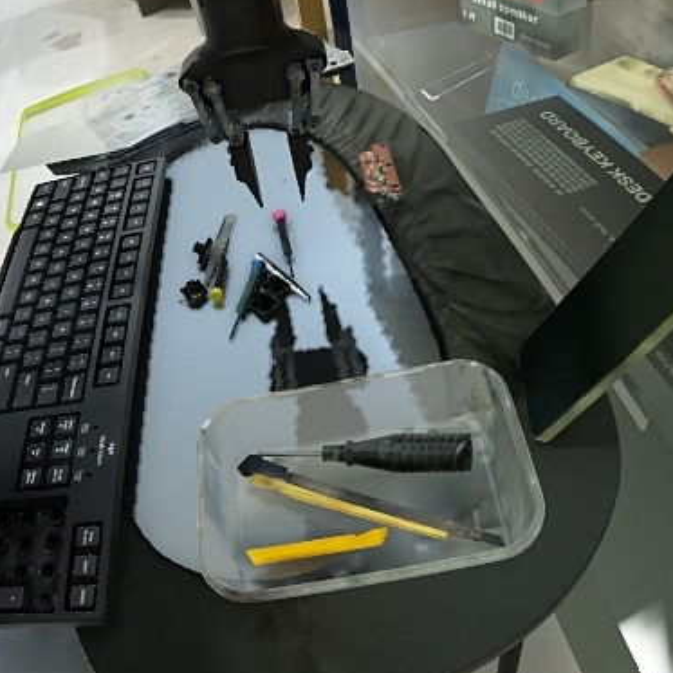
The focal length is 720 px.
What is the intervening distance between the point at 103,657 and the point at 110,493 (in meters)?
0.097

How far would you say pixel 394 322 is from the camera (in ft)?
1.583

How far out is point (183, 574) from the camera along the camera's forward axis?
1.220 ft

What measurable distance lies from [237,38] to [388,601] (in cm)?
32.2

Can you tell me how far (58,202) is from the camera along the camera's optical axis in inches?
23.73

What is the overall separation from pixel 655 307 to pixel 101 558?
319 millimetres

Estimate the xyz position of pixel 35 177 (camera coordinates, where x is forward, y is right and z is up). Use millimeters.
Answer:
(1135, -513, 278)

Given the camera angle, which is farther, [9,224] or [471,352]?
[9,224]

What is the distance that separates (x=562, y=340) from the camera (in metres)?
0.397

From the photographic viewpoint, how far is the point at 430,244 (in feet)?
1.714

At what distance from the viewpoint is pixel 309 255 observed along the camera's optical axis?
0.537m

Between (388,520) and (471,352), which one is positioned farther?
(471,352)

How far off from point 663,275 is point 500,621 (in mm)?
190

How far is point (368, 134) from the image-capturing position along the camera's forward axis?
630 millimetres

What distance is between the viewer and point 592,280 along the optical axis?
0.382 m

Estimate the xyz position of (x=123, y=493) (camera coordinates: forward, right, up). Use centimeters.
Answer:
(41.6, -13.0, -9.5)

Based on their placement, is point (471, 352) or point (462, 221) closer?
point (471, 352)
